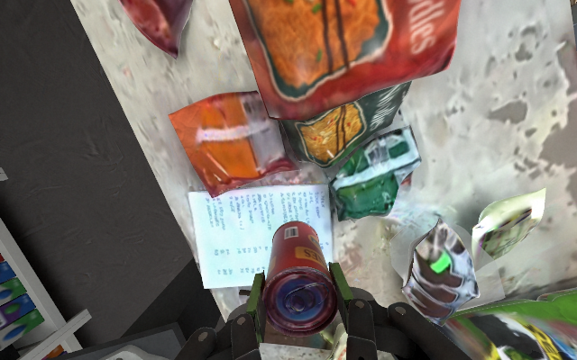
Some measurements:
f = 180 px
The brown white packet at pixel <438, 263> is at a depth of 0.212 m.
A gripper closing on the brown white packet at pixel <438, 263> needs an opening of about 0.103 m.
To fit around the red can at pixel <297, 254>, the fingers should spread 0.048 m.
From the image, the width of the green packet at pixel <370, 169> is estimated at 0.116 m.
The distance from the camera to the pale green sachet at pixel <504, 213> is 0.221 m.
